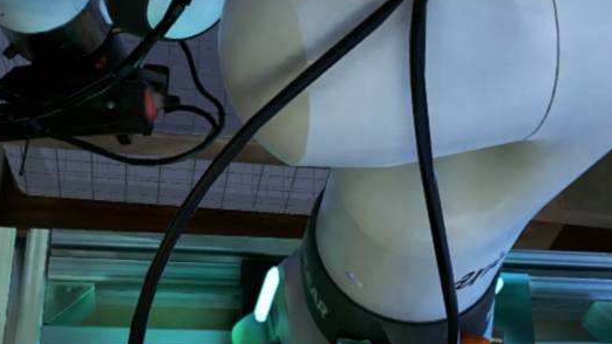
The camera sees the spot at pixel (468,180) at a depth of 59.5 cm.
In camera coordinates, the spot at pixel (561,283) has a depth of 86.6 cm.
As the crow flies, the spot at pixel (468,180) to the spot at pixel (561,283) is 30.1 cm.
Of the spot at pixel (181,307) and the spot at pixel (111,227), the shallower in depth is the spot at pixel (181,307).
In camera coordinates, the spot at pixel (544,246) has a depth of 148.5 cm.
